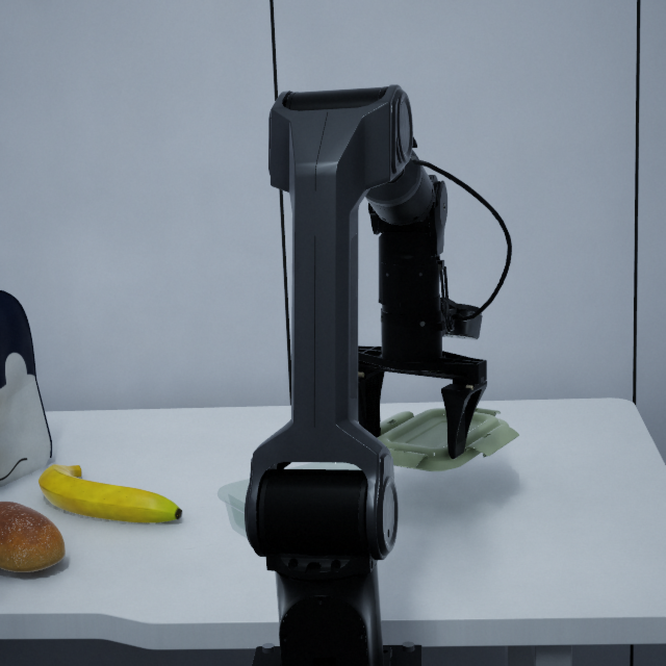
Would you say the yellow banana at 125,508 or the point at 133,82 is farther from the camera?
The point at 133,82.
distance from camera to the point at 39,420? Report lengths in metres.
About 1.52 m.
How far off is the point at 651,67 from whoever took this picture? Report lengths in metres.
About 1.61 m.
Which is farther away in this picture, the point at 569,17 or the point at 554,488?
The point at 569,17.
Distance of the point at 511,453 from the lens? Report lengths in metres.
About 1.50 m.
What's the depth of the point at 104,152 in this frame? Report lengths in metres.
About 1.68 m.
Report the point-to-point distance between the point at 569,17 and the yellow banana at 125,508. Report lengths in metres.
About 0.77 m.
